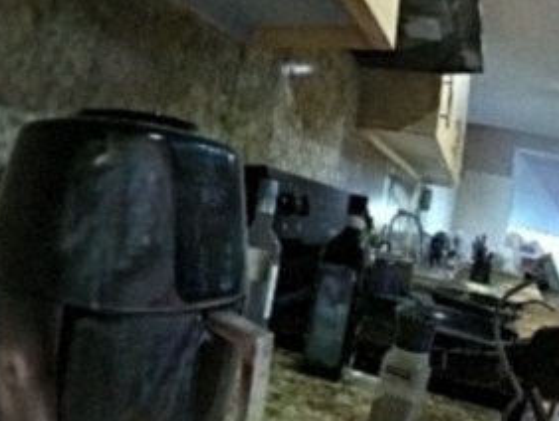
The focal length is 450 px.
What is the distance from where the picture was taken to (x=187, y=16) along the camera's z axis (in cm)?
71.6

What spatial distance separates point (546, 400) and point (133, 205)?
41.0 centimetres

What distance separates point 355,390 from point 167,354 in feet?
1.41

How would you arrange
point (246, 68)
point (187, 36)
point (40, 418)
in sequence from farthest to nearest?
point (246, 68), point (187, 36), point (40, 418)

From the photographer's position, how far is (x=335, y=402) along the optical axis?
0.63 metres

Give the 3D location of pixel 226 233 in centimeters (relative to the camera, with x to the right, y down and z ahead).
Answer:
(-4.9, 2.1, 42.2)

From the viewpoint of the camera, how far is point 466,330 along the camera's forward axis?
957mm

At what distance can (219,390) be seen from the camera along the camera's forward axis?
42.5cm

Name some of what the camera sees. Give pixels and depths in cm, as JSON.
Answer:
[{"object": "black air fryer", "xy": [110, 243], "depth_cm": 33.7}, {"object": "dark green glass bottle", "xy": [326, 352], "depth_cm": 70.8}]

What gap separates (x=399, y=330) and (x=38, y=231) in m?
0.42

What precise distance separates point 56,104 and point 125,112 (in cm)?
18.5

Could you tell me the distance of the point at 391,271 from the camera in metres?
1.26

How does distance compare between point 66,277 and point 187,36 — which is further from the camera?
point 187,36

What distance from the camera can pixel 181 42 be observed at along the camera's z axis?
2.345 ft

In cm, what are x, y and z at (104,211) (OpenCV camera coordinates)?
(-13.8, -0.1, 33.8)

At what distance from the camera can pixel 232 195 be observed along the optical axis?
1.436 ft

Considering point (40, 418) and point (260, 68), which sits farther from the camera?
point (260, 68)

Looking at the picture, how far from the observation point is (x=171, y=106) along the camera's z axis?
72.0 centimetres
